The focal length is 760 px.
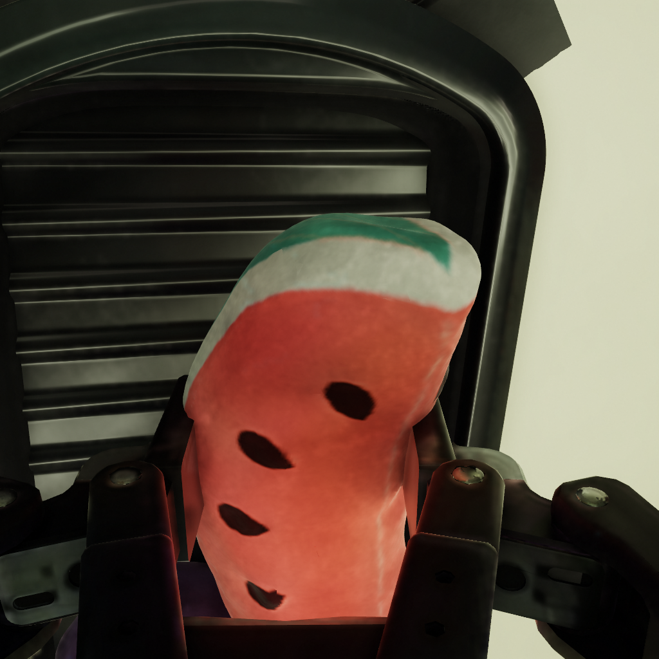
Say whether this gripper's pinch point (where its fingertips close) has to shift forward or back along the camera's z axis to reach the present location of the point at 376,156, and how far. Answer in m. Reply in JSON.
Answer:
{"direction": "forward", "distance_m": 0.037}

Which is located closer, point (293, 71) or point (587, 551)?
point (587, 551)

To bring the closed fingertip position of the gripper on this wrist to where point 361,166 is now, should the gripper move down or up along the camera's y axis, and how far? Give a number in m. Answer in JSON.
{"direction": "up", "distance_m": 0.062}

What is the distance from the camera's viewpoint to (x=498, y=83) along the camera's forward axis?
0.590ft

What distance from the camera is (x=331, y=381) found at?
0.13 meters

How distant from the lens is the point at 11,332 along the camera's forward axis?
0.20 m

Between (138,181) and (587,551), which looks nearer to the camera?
(587,551)

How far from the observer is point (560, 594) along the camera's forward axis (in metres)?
0.12

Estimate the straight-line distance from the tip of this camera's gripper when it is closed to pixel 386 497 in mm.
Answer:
28

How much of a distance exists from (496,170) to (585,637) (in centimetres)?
11.3

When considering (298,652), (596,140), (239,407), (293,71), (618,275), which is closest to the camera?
(298,652)

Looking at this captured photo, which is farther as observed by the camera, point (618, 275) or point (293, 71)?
point (618, 275)

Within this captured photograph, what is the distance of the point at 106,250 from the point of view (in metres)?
0.20

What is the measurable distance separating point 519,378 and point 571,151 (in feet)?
0.25

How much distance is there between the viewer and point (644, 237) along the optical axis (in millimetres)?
246

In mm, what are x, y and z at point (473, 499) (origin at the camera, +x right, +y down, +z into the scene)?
(22, 26, 116)

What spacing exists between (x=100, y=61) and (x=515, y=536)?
124 mm

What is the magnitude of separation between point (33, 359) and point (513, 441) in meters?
0.16

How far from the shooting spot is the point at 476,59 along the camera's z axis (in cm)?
17.7

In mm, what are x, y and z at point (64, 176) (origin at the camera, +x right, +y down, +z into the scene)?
(-65, -38, 189)

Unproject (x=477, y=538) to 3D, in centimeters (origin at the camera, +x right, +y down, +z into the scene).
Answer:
(2.1, 2.9, 10.7)

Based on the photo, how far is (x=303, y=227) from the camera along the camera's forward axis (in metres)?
0.13

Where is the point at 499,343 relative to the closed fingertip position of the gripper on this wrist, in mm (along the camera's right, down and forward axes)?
(52, -14, 38)

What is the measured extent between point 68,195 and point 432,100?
9.3cm

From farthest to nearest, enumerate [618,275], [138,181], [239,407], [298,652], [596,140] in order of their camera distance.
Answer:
[618,275] → [596,140] → [138,181] → [239,407] → [298,652]

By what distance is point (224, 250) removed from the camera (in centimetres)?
20.7

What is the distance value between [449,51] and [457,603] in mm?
127
